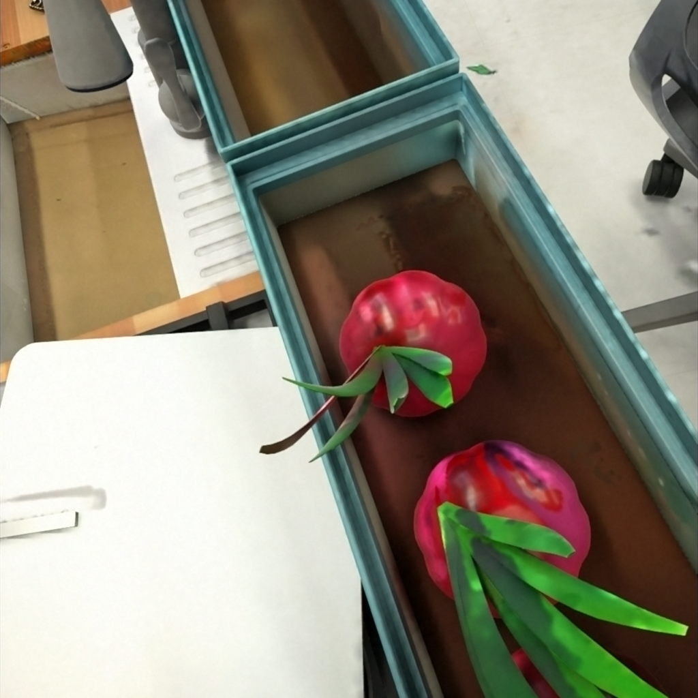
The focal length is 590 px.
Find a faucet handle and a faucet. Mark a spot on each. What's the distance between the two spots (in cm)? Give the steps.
Faucet handle: at (180, 102), depth: about 38.8 cm
Faucet: at (85, 48), depth: about 29.2 cm
Gap in the image plane: about 2.4 cm
Depth gap = 38.8 - 29.2 = 9.6 cm
Total distance = sqrt(gap in the image plane^2 + depth gap^2) = sqrt(2.4^2 + 9.6^2) = 9.9 cm
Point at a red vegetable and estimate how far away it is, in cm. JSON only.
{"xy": [491, 497], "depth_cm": 15.5}
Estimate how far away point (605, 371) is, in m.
0.18
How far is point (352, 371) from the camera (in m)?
0.19
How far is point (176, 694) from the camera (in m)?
0.26
